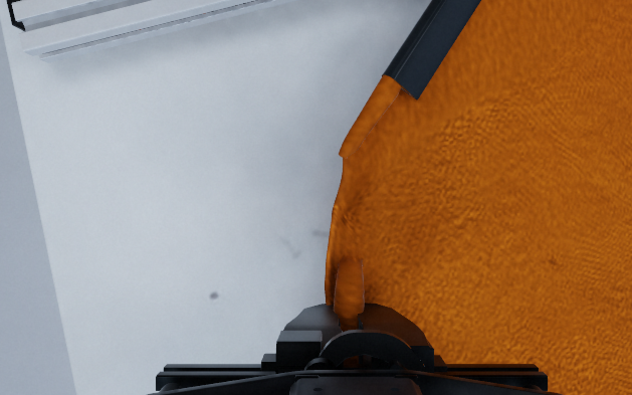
Prompt: How far are the surface at 263,94 and the surface at 247,34 from each other?
Options: 1.0 inches | 0.5 inches | 0.1 inches | 0.3 inches
Response: 1.0 inches

Prompt: what depth is the surface at 136,334 at
Options: 18.7 inches | 9.4 inches
Response: 9.4 inches

Prompt: the surface at 234,394 vs the surface at 312,291, which is further away
Options: the surface at 312,291 | the surface at 234,394
Response: the surface at 312,291

